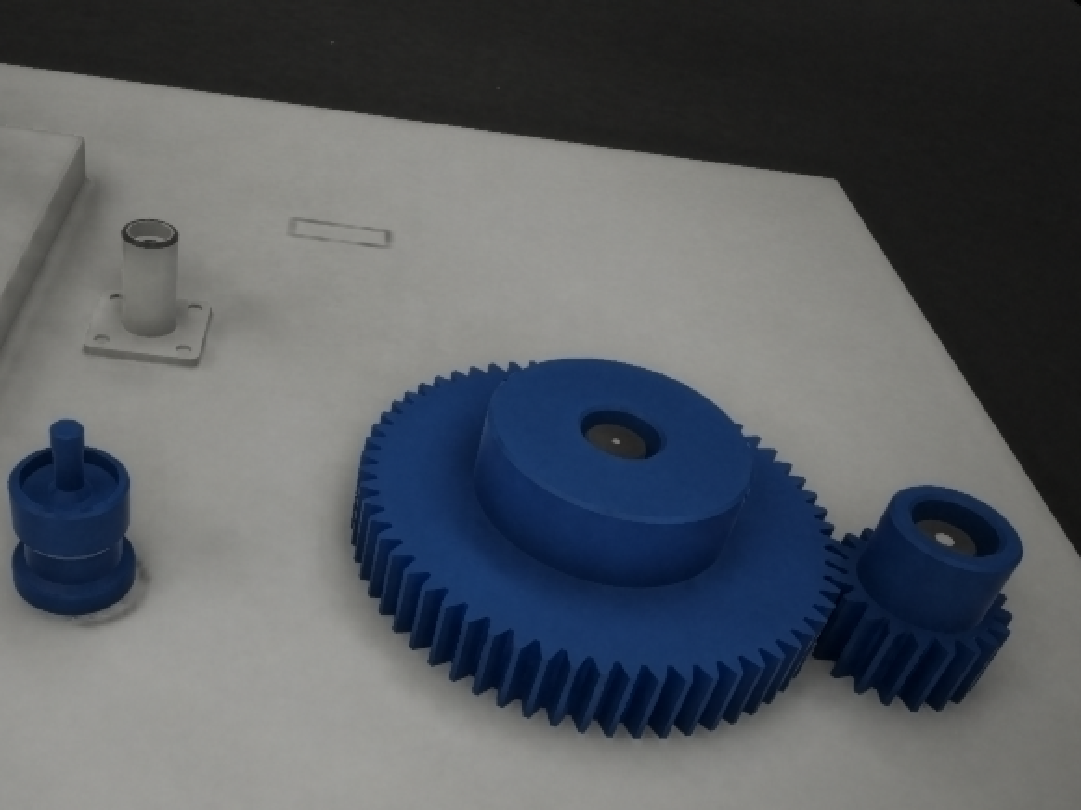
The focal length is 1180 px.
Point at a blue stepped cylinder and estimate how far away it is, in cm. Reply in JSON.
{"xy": [51, 556], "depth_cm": 13.2}
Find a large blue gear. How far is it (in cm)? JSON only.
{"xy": [526, 517], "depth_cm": 13.8}
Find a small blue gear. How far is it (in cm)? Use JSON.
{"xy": [909, 610], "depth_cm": 13.8}
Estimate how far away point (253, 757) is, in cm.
12.5
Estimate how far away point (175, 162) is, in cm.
23.1
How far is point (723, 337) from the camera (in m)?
0.21
